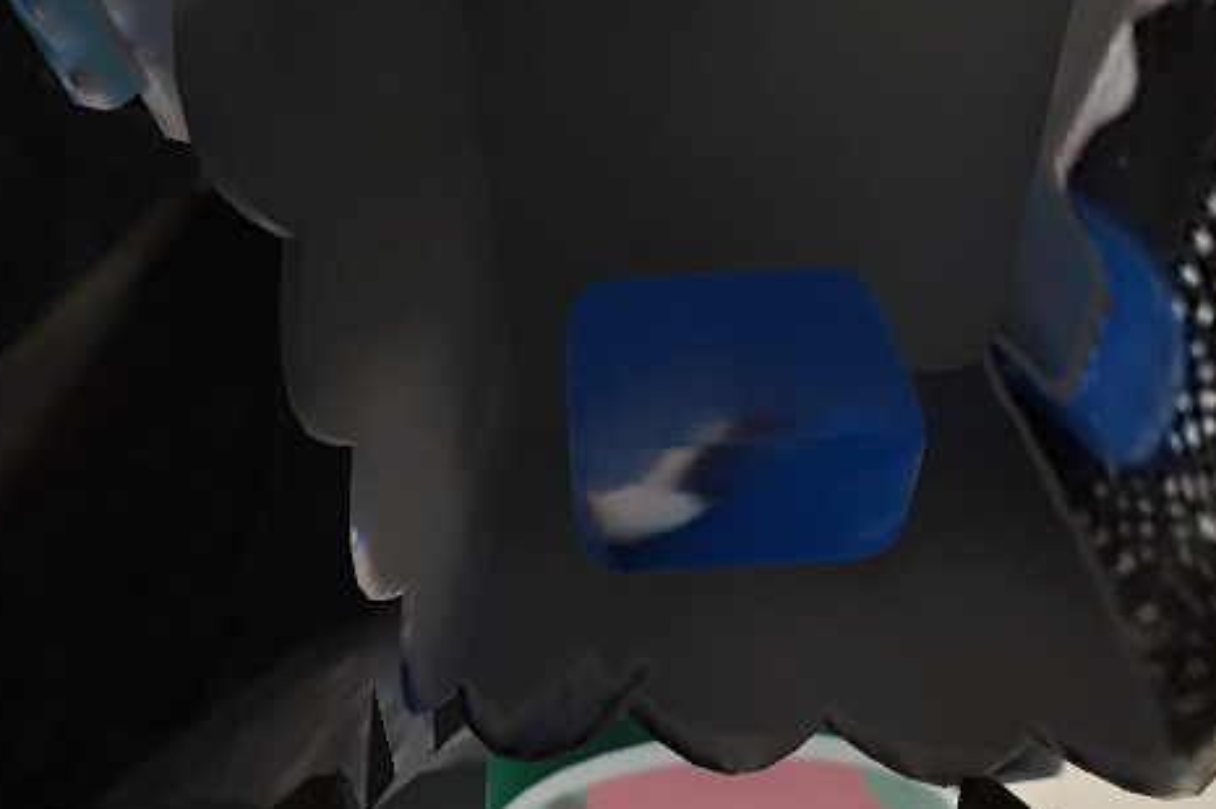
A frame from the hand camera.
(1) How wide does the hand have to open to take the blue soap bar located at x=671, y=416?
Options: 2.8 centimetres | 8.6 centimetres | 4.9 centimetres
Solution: 4.9 centimetres
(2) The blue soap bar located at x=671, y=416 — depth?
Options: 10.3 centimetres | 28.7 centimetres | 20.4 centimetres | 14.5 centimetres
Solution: 14.5 centimetres
